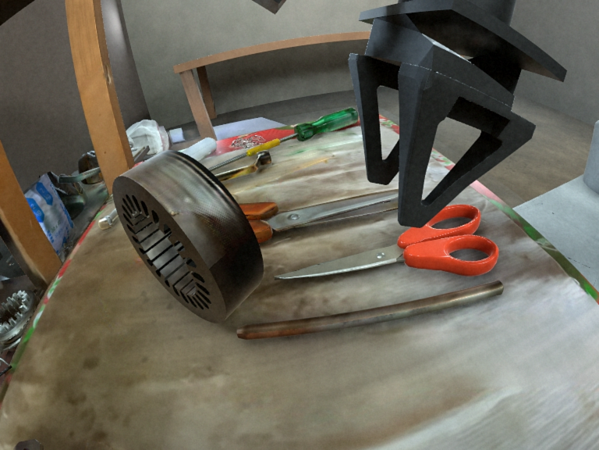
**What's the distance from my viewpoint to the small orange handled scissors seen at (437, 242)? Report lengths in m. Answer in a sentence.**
The camera is 0.180 m from the small orange handled scissors seen at (437, 242).

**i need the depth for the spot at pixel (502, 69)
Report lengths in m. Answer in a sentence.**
The depth is 0.103 m.

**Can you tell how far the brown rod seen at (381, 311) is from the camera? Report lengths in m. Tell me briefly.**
0.149 m, roughly.

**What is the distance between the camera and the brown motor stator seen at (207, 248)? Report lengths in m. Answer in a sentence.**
The depth is 0.119 m.

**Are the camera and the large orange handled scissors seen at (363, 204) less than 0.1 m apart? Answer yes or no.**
no

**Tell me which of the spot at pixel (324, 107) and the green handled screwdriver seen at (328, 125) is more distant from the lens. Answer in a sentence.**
The spot at pixel (324, 107) is the more distant one.

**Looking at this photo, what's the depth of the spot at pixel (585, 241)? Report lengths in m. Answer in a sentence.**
It's roughly 0.239 m from the lens.

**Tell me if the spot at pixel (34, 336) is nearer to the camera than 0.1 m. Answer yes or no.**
no

